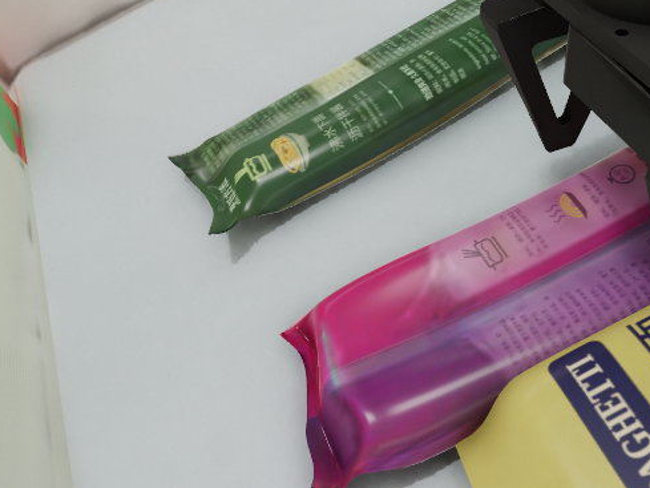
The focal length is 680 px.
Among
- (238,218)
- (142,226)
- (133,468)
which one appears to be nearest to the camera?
(133,468)

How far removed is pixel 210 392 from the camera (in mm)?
339

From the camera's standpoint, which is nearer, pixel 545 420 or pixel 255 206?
pixel 545 420

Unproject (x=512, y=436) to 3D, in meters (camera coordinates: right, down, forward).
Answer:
(0.068, 0.070, 0.244)

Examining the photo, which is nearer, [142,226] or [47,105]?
[142,226]

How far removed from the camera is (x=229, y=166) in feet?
1.342

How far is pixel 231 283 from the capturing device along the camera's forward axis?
380mm

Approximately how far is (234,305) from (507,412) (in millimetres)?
168

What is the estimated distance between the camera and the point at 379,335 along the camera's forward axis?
29.2 centimetres

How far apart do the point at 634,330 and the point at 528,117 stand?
0.166 meters

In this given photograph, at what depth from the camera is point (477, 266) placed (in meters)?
0.298

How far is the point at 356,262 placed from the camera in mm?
356

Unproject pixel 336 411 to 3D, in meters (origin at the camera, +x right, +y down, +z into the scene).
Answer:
(0.005, 0.067, 0.278)

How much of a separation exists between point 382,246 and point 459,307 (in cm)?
7.6

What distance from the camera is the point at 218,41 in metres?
0.554

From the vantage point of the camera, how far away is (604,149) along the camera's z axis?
0.342 m

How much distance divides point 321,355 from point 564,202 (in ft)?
0.417

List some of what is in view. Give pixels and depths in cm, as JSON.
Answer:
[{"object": "green pasta bag", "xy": [376, 125], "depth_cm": 38.5}]
